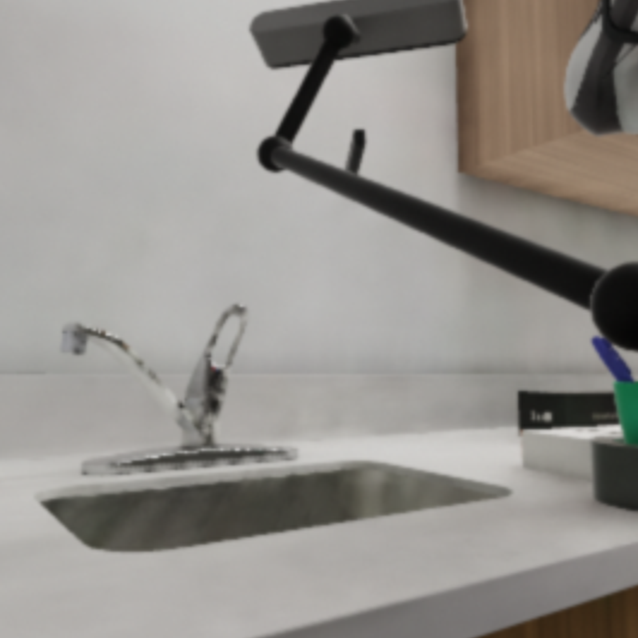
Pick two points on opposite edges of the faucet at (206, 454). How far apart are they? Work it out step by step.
Physical span ≈ 23.7 cm
Opposite edges: (82, 465), (292, 448)
Apparent span = √((292 − 82)² + (465 − 448)²) = 211 px
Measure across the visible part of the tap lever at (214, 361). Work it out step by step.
Physical span ≈ 13.3 cm
Opposite edges: (198, 417), (231, 304)
Apparent span = √((231 − 198)² + (417 − 304)²) = 118 px
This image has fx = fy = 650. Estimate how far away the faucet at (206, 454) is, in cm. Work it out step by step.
Distance = focal length × physical span ÷ apparent span = 650 × 23.7 ÷ 211 = 73.0 cm
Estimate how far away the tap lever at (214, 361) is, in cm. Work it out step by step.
Distance = focal length × physical span ÷ apparent span = 650 × 13.3 ÷ 118 = 73.3 cm
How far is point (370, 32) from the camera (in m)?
0.516
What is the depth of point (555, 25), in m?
1.125
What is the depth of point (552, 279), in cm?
20.7
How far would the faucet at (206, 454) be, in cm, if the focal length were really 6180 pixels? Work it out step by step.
Distance = focal length × physical span ÷ apparent span = 6180 × 23.7 ÷ 211 = 694.2 cm
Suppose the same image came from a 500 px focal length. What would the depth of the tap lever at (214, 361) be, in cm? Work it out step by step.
Distance = focal length × physical span ÷ apparent span = 500 × 13.3 ÷ 118 = 56.4 cm
